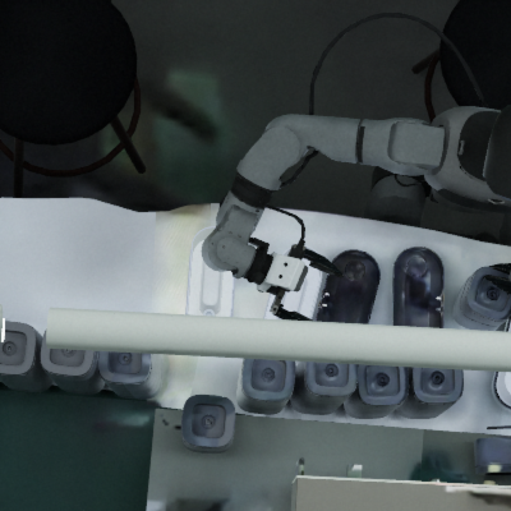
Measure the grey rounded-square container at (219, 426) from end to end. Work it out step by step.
Physical size: about 8.2 cm
Endpoints: (208, 395), (208, 450)
Size in the image = 450 - 395 = 55 px
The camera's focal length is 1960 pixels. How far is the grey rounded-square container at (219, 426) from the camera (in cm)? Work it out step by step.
Distance from the camera = focal length * physical size / size in the image = 1960 * 8.2 / 55 = 292.2 cm
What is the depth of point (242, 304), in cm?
313.2
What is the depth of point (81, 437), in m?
3.069
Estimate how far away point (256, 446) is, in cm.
298.1
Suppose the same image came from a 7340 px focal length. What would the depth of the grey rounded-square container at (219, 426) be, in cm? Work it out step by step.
Distance from the camera = focal length * physical size / size in the image = 7340 * 8.2 / 55 = 1094.3 cm
